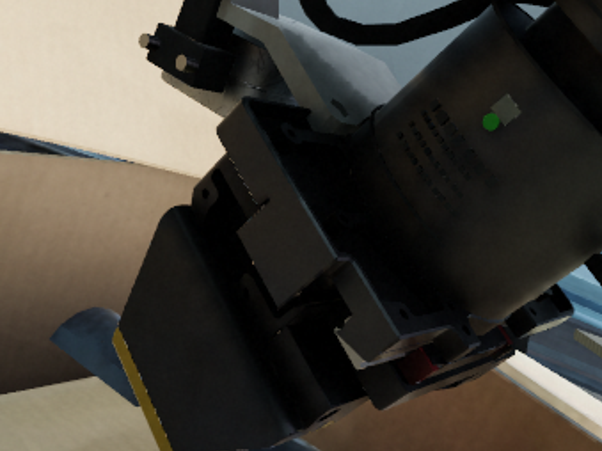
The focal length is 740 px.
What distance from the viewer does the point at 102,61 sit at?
1.049 ft

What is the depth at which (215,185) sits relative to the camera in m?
0.172

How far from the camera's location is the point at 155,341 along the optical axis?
178 millimetres

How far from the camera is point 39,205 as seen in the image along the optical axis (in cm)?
30.0

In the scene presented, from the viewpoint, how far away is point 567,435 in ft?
0.841

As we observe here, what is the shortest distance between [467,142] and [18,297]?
0.764 feet

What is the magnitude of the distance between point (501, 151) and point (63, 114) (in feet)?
0.683

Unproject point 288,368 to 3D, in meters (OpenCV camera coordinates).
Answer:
(-0.003, 0.031, 0.160)

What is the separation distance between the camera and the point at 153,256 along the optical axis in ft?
0.583

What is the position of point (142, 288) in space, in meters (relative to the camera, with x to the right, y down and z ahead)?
(-0.039, 0.015, 0.180)

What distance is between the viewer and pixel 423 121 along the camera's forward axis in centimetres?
15.3

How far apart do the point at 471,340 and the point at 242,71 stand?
9.6 centimetres

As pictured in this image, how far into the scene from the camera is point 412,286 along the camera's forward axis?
15.8cm

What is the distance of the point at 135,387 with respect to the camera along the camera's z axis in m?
0.183

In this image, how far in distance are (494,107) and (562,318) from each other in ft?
0.269

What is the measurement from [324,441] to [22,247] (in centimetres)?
15.1

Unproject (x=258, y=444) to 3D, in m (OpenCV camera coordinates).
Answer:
(-0.009, 0.047, 0.158)
